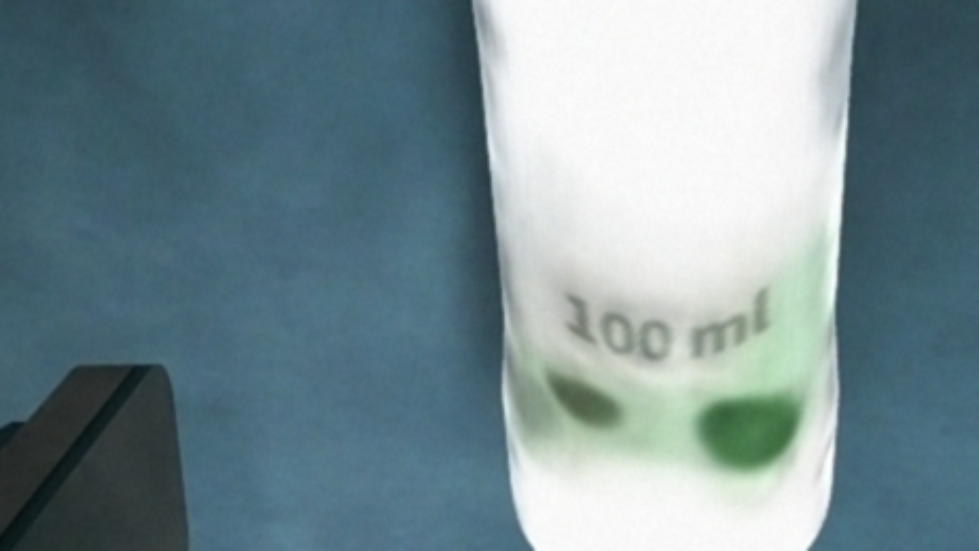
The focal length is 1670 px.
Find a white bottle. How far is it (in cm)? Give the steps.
Location: (687, 162)
Edges: (489, 161), (844, 158)
Size in pixels = sqrt((844 - 489)^2 + (161 - 158)^2) = 355 px
Actual size: about 3.5 cm
Depth = focal length * actual size / size in pixels = 1670 * 3.5 / 355 = 16.5 cm
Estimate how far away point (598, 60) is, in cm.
14.5
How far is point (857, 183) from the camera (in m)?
0.200
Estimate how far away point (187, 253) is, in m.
0.205
